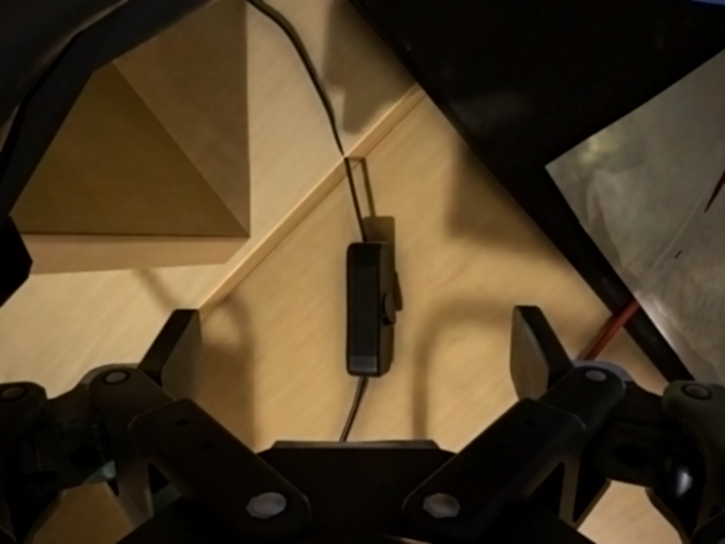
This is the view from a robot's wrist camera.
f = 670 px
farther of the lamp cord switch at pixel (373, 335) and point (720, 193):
The lamp cord switch at pixel (373, 335)
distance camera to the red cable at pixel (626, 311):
0.26 m
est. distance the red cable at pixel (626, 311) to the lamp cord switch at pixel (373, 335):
0.10 m
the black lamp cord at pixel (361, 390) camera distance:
0.30 m
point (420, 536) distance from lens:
0.09 m
